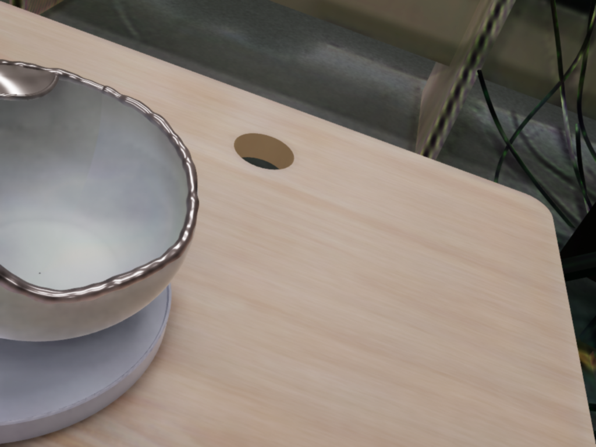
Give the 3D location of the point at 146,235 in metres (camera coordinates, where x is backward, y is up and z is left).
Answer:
(-0.357, -0.006, 0.081)

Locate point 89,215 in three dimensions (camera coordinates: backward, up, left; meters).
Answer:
(-0.367, 0.004, 0.115)

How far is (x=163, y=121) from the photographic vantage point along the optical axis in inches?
13.18

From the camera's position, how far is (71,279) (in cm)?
34.1

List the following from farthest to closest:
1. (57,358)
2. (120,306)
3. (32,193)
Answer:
(32,193)
(57,358)
(120,306)

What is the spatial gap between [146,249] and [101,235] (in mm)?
30

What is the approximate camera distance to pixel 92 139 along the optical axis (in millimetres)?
361

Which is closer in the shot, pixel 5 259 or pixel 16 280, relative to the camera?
pixel 16 280

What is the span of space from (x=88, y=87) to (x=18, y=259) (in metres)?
0.095

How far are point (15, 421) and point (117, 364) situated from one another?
2.09 inches

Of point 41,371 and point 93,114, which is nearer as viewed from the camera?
point 41,371

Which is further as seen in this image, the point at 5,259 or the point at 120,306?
the point at 5,259

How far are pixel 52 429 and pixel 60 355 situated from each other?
0.113 ft

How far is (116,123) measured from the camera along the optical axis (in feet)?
1.157

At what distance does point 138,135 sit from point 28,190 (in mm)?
68

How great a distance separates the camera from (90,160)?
1.201 ft

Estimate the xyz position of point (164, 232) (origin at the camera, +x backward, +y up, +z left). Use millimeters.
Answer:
(-350, -5, 70)

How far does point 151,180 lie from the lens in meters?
0.360

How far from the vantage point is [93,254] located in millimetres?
356

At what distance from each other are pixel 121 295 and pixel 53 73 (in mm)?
120

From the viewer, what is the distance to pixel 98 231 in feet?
1.195

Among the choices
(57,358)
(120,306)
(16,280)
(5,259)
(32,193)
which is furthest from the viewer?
(32,193)

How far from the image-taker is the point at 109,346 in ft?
1.067
